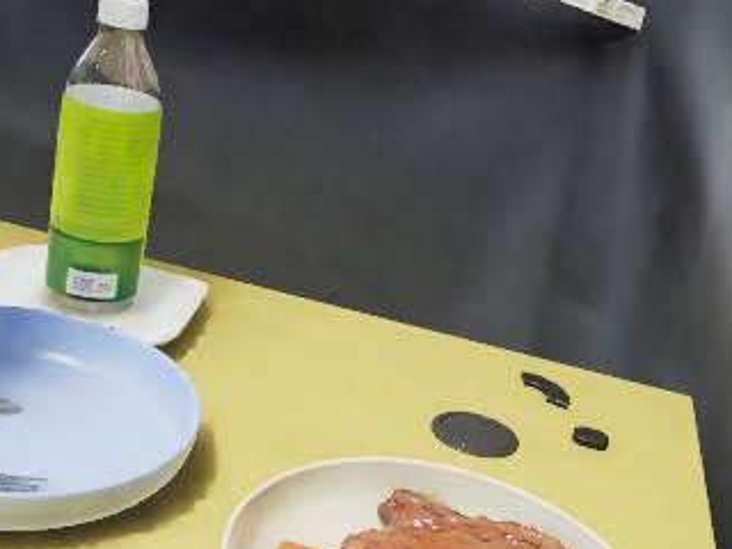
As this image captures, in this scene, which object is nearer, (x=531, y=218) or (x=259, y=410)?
(x=259, y=410)

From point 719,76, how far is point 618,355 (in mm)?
291

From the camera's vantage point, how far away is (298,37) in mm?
1337

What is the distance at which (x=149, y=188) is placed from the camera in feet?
2.789

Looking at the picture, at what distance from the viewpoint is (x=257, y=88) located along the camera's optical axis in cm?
137.3

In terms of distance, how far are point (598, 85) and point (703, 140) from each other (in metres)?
0.148

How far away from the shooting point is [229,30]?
136.8 centimetres

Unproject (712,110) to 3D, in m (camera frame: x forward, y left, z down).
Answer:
(1.090, -0.297, -0.140)

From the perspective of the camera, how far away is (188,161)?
143.1 centimetres

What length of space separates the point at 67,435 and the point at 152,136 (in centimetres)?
21.4

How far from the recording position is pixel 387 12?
4.220 feet

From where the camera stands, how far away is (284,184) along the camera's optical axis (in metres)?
1.390

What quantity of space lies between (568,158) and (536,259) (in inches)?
4.34

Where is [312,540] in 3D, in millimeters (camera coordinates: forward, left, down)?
(663, 27, 137)

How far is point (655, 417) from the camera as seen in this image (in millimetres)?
903

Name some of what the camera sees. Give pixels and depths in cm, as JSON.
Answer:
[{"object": "green drink bottle", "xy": [117, 117], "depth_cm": 80.9}]
